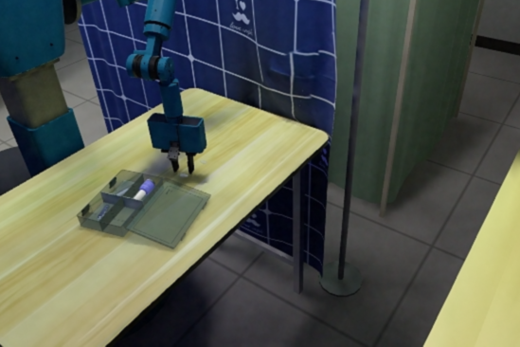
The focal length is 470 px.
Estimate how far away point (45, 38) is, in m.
1.242
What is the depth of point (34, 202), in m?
1.249
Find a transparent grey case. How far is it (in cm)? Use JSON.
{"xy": [179, 209], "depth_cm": 120.0}
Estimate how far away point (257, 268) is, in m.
2.002
